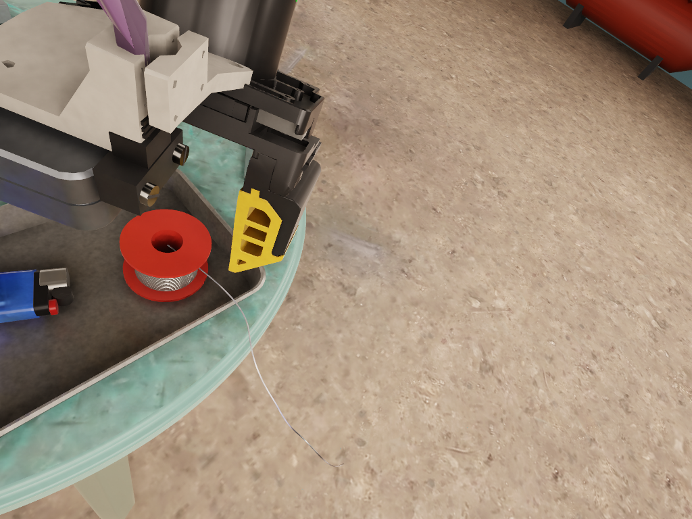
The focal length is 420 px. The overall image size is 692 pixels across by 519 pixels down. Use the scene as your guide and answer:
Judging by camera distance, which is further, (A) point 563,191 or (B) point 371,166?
(A) point 563,191

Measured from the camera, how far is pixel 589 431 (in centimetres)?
86.5

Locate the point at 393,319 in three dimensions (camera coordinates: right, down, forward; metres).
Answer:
(0.098, 0.124, 0.871)

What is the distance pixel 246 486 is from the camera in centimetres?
60.6

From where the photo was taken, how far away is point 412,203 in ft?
3.642

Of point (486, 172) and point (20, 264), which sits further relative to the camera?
point (486, 172)

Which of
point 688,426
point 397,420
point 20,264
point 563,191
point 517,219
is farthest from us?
point 563,191

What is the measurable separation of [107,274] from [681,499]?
1109 mm

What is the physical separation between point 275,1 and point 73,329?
0.594 ft

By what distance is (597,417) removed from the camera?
2.933ft

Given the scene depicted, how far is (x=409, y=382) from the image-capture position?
0.795 m

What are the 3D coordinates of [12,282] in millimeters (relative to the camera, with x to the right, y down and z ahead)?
(-163, 11, 206)

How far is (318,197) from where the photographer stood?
1.016 m

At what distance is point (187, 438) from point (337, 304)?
360 millimetres

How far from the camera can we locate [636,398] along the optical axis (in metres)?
0.964

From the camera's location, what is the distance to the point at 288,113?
0.156 meters

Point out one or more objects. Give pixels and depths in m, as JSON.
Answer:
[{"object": "blue lighter", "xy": [30, 296], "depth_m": 0.205}, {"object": "red solder spool", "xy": [149, 238], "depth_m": 0.226}]

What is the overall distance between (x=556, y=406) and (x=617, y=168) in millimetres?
1222
